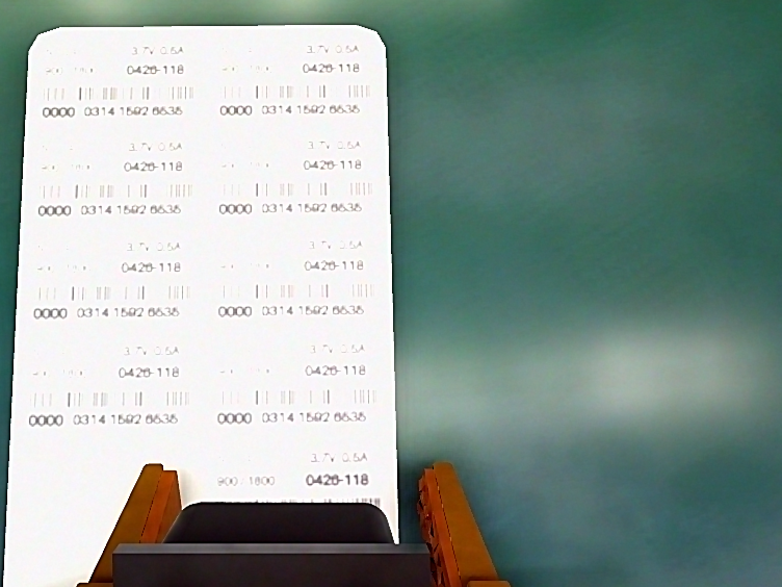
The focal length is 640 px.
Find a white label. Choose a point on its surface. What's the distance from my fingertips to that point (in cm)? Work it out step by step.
Where the fingertips would meet: at (298, 488), depth ≈ 14.5 cm
White label: at (88, 381), depth ≈ 16.2 cm
Ahead = object depth - fingertip depth = 16.2 - 14.5 = 1.7 cm
Right of the fingertips ≈ -5.3 cm
Down from the fingertips ≈ -2.3 cm
Straight-line distance = √(ahead² + right² + down²) = √(1.7² + (-5.3)² + (-2.3)²) = 6.0 cm
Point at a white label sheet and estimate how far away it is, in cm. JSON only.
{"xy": [66, 498], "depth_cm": 15.8}
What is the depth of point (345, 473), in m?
0.159
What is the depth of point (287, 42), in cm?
17.3
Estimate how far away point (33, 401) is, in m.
0.161
